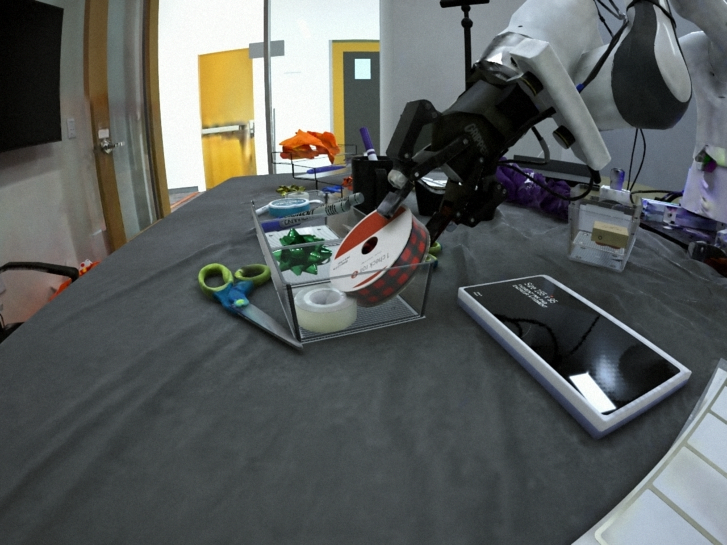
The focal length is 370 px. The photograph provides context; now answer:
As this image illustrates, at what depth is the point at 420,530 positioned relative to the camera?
0.464 ft

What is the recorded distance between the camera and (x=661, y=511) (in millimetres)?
118

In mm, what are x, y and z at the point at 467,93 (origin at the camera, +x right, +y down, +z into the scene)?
(95, -164, 304)

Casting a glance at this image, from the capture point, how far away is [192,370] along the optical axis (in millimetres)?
252

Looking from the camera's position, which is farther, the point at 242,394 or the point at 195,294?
the point at 195,294

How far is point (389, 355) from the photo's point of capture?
274mm

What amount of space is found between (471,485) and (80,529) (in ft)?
0.681

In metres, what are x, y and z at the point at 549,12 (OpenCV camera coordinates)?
(0.188, -0.264, 0.277)

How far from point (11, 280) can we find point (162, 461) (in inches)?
71.87

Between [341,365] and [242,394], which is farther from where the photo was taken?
[341,365]

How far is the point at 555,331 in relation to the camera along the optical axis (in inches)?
10.35

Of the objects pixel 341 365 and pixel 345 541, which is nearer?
pixel 345 541

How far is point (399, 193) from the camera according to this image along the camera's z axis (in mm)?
315

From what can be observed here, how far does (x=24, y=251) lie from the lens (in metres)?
1.268

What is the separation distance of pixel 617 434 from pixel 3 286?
6.613 feet

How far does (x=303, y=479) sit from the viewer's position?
0.560 feet

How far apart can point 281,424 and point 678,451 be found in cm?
24.9

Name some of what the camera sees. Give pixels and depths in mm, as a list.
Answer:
- chair (42, 267): 750 mm
- clear bin (605, 230): 396 mm
